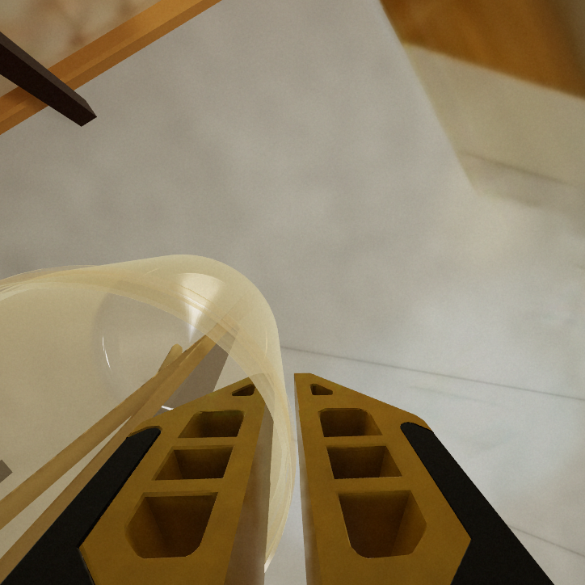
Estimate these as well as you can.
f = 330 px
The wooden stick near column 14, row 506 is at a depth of 87 millimetres.
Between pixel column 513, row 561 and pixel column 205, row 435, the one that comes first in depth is pixel column 513, row 561.
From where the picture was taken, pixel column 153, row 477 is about 53 millimetres away.
